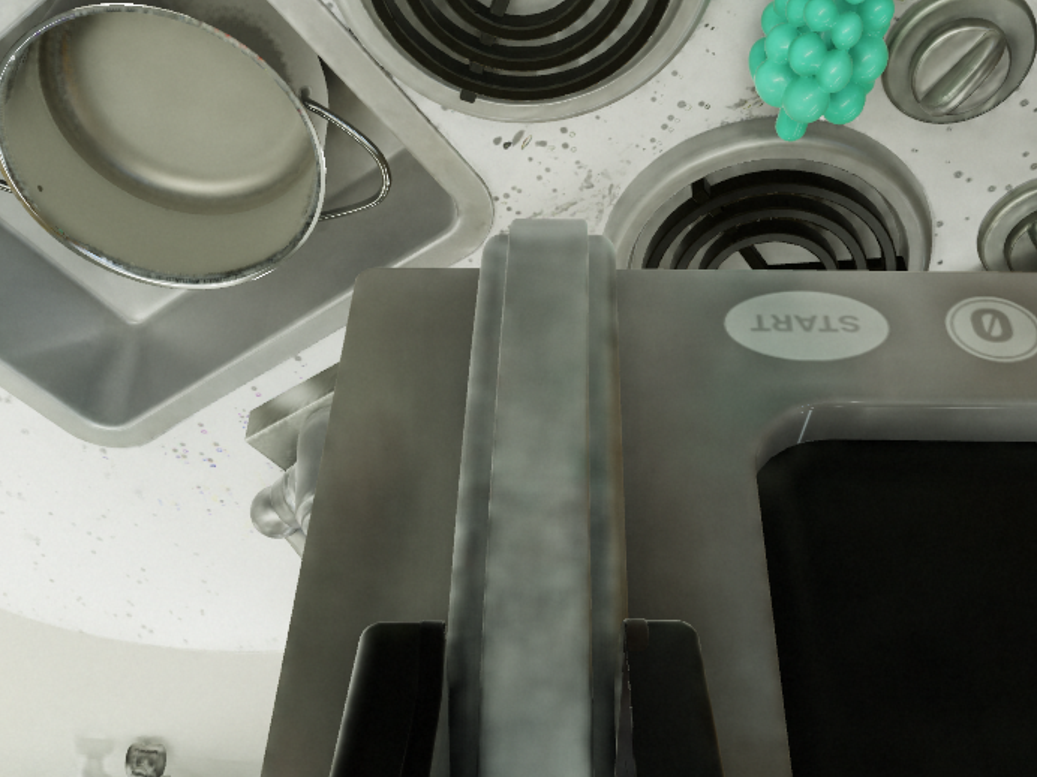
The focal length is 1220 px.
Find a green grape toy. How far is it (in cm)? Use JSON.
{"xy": [830, 32], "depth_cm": 39.1}
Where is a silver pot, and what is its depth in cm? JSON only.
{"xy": [206, 75], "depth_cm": 51.6}
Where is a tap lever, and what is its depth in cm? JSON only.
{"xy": [277, 514], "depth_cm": 55.5}
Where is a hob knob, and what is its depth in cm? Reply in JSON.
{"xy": [947, 72], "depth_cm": 42.7}
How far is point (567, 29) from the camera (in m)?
0.423
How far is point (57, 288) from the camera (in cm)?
59.0
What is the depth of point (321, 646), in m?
0.146
